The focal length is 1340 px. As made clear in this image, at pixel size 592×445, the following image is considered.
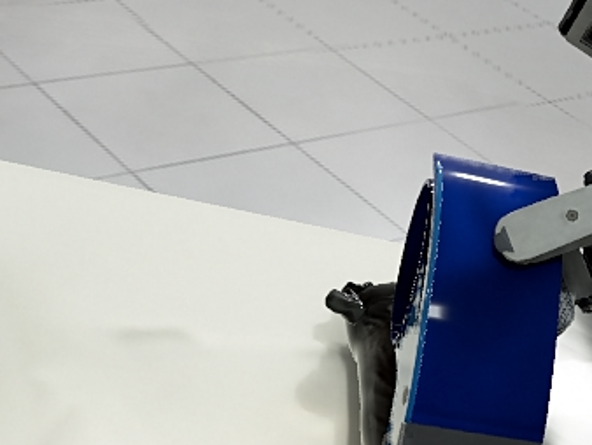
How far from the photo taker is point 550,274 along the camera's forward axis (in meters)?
0.533

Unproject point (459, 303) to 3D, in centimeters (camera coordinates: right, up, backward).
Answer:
(6.5, -3.2, -52.6)

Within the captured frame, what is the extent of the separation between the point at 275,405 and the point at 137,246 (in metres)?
0.152

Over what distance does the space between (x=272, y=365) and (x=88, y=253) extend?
132mm

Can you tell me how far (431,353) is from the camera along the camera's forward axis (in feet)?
1.707

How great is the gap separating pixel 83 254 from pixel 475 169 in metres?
0.257

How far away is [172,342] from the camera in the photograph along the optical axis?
2.210 ft

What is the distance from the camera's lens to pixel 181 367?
657 mm

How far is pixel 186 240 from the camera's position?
29.95 inches

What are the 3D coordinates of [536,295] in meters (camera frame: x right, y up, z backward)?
(0.096, -0.029, -0.530)

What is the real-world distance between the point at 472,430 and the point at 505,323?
0.145 ft

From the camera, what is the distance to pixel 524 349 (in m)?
0.523

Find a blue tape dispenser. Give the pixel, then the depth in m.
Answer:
[463,324], 0.523 m

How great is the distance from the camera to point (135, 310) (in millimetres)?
693

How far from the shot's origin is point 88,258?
2.395ft
